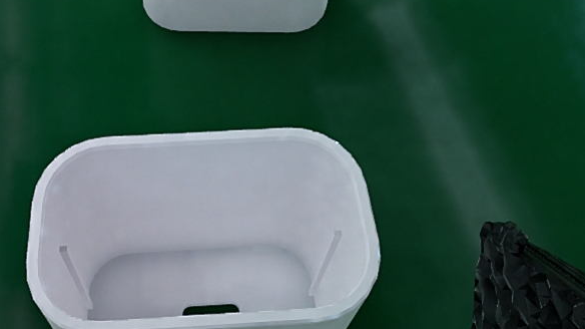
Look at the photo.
Relative to the gripper, how far over to the left or right is the spot at (x=483, y=98)? Answer: right: 0.07 m
The spot at (x=573, y=160), left or right of the fingertips, and how much? Answer: right: 0.08 m
Give the straight-line distance between the white plastic case at (x=276, y=218) and the tool tip. Answer: 0.02 m
In gripper-forward terms, how far away is the spot at (x=483, y=98) from the tips? Answer: 0.05 m
